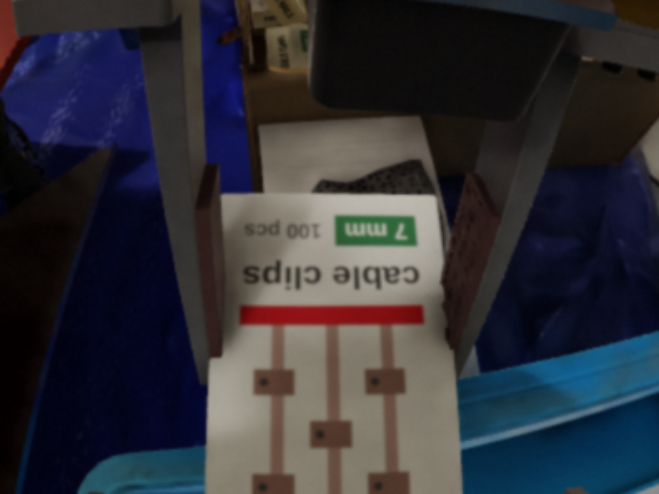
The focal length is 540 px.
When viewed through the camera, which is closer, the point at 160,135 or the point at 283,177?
the point at 160,135

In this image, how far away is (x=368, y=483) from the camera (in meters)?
0.12

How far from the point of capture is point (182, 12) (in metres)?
0.08

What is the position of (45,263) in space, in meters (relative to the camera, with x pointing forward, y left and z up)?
(0.318, 0.185, -0.010)

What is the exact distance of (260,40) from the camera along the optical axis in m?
0.59

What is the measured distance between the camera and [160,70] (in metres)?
0.08

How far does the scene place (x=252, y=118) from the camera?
392mm

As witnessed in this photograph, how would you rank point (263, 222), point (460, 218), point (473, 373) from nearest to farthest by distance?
1. point (460, 218)
2. point (263, 222)
3. point (473, 373)

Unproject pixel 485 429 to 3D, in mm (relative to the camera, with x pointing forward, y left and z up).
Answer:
(199, -62, -72)

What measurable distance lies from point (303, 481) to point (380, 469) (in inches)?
0.72

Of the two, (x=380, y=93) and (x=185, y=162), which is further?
(x=185, y=162)

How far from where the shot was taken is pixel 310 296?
138 millimetres

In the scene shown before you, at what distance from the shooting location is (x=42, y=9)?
0.07 meters

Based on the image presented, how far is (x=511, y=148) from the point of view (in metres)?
0.10

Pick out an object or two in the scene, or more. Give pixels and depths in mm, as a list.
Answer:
- small white cable clip box (353, 363): 131 mm

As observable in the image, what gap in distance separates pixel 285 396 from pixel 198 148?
6.2 centimetres

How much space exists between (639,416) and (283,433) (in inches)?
16.71

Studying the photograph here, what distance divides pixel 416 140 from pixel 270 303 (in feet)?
0.94
